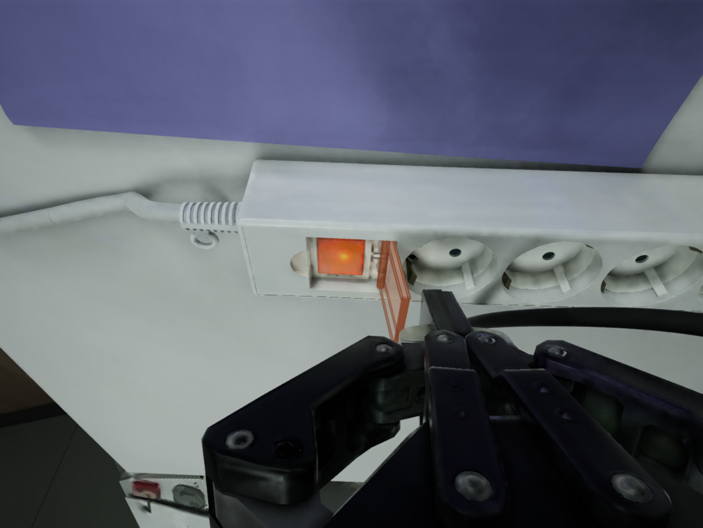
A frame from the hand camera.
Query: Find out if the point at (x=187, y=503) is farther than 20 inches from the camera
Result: Yes.
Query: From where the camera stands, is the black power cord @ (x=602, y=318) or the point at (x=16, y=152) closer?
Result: black power cord @ (x=602, y=318)
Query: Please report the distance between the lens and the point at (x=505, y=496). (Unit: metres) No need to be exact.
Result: 0.07
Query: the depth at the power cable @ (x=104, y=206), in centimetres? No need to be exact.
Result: 20
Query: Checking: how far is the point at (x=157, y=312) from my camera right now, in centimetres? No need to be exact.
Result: 27
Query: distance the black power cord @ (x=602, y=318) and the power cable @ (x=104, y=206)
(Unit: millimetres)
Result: 206
